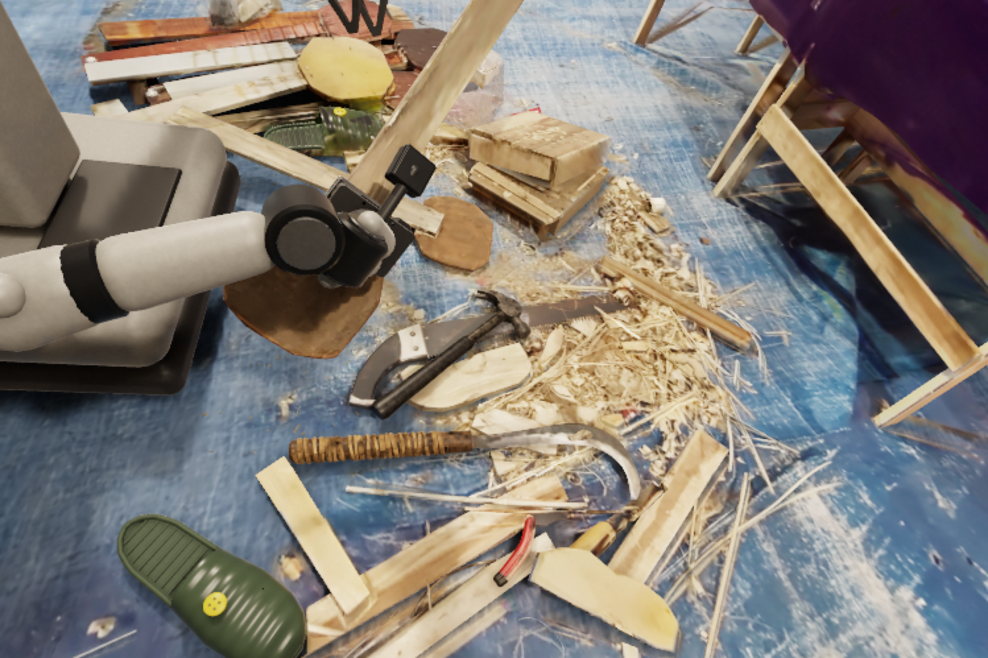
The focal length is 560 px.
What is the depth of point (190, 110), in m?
1.128
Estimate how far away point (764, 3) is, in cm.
118.6
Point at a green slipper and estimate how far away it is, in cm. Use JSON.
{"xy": [186, 574], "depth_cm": 75.8}
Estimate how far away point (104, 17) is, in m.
1.403
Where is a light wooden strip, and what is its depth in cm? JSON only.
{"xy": [677, 503], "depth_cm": 94.3}
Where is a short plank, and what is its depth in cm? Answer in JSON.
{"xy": [300, 500], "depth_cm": 84.0}
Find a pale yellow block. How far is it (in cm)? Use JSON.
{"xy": [598, 584], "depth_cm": 82.6}
